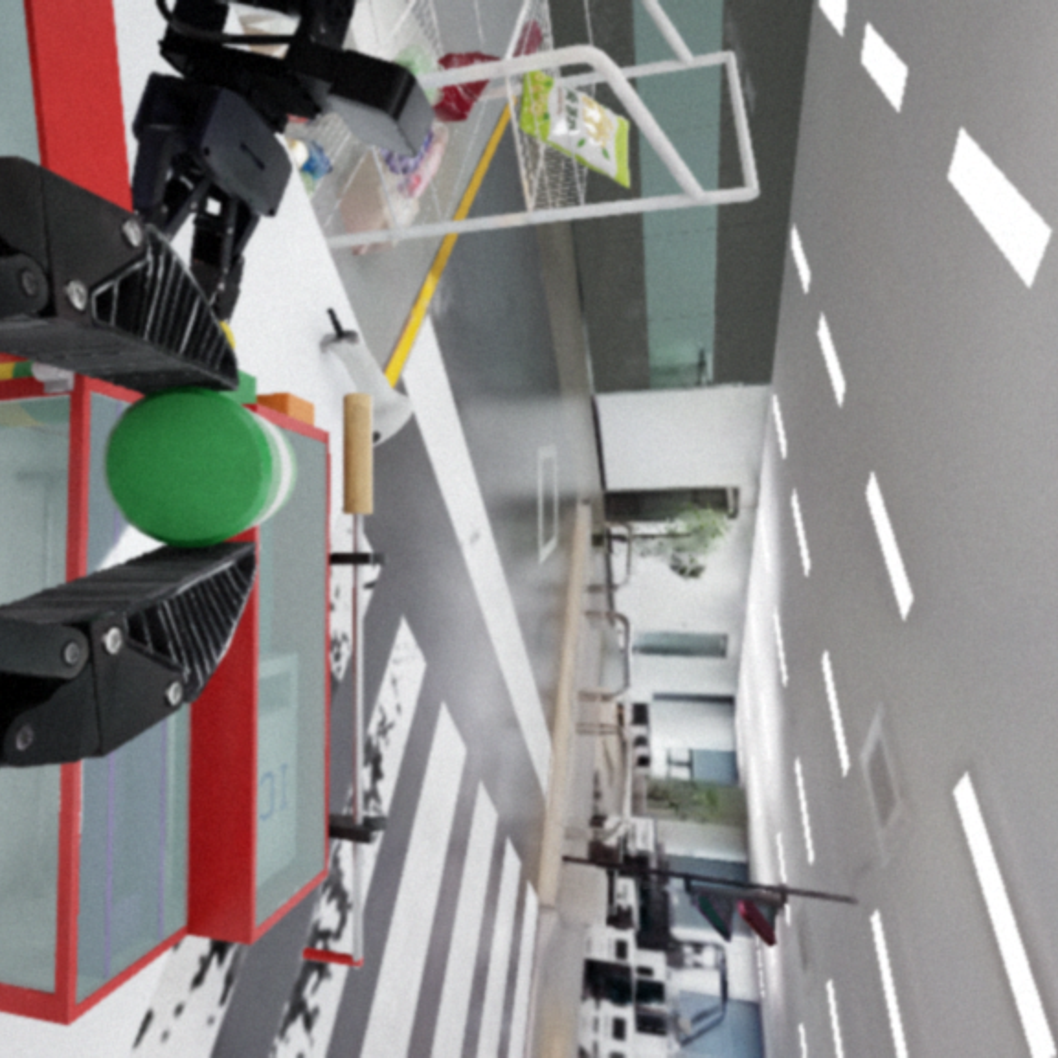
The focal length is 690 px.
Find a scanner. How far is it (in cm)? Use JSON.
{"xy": [348, 340], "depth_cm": 84.7}
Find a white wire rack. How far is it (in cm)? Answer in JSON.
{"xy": [518, 67], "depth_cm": 110.6}
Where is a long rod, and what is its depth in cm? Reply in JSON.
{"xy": [364, 469], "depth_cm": 45.6}
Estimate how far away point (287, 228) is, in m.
0.79
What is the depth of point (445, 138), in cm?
153.4
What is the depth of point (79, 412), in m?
0.31
